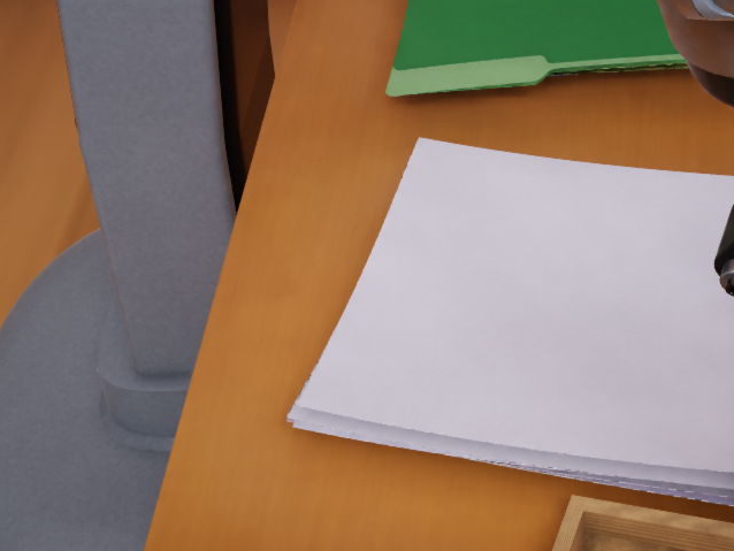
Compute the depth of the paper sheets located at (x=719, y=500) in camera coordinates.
0.807 meters
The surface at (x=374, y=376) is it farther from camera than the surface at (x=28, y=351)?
no
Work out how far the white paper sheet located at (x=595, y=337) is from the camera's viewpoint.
0.898 meters
